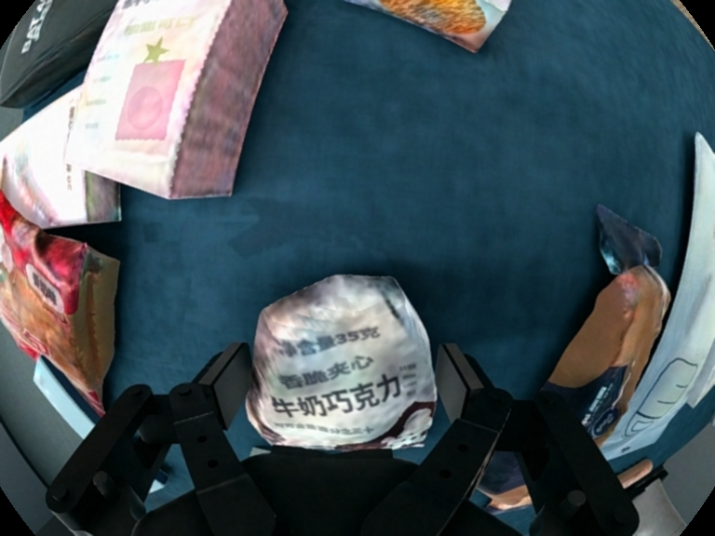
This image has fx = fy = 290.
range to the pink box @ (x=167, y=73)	67 mm
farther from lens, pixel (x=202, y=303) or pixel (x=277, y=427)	Pixel (x=202, y=303)
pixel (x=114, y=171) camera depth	74 mm
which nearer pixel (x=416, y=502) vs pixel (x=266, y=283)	Pixel (x=416, y=502)
